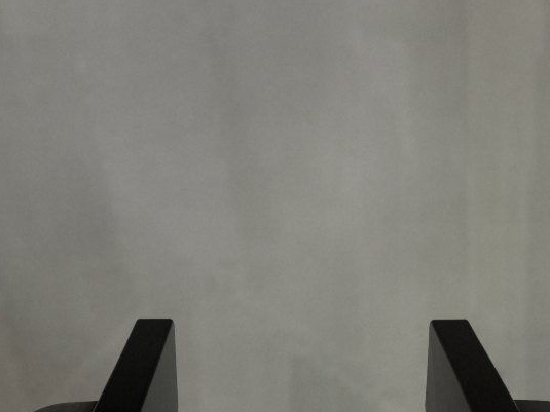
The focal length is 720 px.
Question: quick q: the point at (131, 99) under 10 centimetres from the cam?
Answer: No

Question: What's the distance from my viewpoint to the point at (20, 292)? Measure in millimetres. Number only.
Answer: 263

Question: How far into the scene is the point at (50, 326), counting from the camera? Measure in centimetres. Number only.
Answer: 26.9

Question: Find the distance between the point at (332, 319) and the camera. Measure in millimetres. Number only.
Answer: 265

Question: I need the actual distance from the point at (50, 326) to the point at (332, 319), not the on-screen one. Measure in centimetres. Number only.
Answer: 10.5

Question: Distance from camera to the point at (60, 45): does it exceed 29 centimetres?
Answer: No

